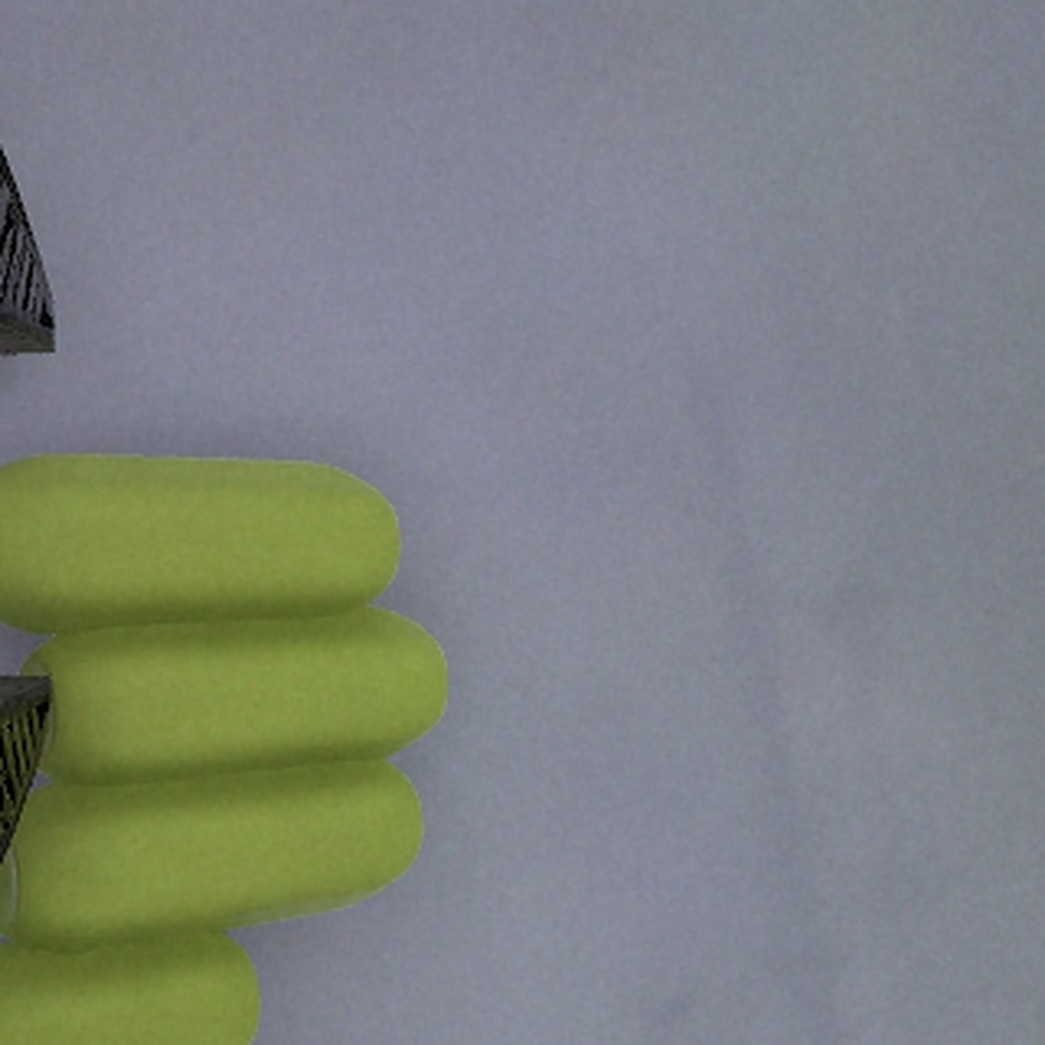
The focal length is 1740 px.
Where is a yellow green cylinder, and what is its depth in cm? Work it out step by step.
Pixel: (138, 543)
Edges: (174, 457), (174, 623)
Size in pixels = 623 - 457 = 166 px
Physical size: about 2.0 cm
Depth = focal length * physical size / size in pixels = 1740 * 2.0 / 166 = 21.0 cm
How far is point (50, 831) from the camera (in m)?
0.19
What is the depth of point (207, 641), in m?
0.20
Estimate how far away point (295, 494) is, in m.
0.21
